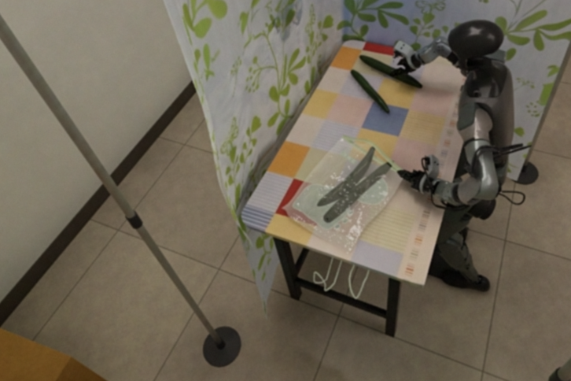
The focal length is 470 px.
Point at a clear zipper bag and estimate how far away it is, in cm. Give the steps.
Position in the image: (358, 186)
Edges: (314, 166), (376, 215)
Size in pixels = √((376 − 314)² + (215 − 166)²) = 79 px
Real size ≈ 27.0 cm
Distance from the camera = focal length × real size ÷ size in pixels = 470 × 27.0 ÷ 79 = 160.6 cm
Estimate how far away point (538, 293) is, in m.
2.005
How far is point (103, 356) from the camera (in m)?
1.962
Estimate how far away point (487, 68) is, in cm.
130.0
